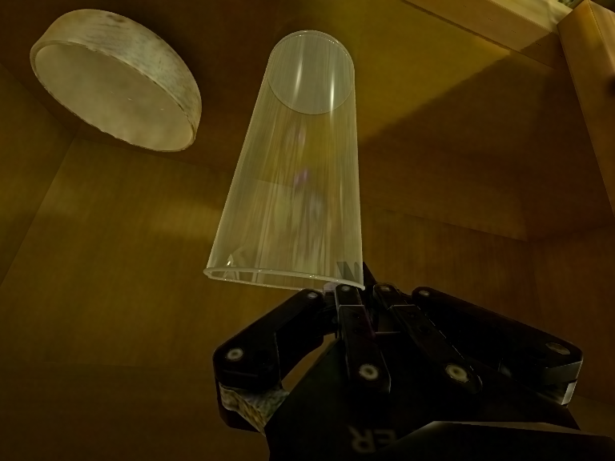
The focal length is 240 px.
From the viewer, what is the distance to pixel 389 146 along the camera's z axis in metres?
0.286

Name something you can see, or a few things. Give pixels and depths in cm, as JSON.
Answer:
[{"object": "white bowl", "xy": [105, 73], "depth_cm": 21.5}, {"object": "plastic cup", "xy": [295, 122], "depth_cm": 13.9}]

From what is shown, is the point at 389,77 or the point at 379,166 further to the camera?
the point at 379,166

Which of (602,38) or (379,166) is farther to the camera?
(379,166)

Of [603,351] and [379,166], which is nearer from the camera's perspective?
[379,166]

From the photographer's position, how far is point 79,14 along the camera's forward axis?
0.500 ft

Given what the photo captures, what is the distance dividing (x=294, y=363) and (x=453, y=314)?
0.247 feet

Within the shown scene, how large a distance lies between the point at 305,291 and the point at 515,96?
9.82 inches

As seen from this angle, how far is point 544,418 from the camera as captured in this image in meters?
0.062

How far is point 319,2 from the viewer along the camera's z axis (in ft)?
0.525

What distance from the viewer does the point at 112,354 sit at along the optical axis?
28.7 cm

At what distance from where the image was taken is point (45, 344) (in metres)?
0.274

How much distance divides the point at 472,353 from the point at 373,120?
0.224m

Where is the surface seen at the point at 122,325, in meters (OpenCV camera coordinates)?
(-0.231, 0.119, 0.298)

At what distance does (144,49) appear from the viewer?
0.531 feet

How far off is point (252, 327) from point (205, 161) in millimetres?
331

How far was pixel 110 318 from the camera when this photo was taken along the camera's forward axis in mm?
296

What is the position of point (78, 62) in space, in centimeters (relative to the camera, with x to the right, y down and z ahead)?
(-18.9, -13.9, 19.6)
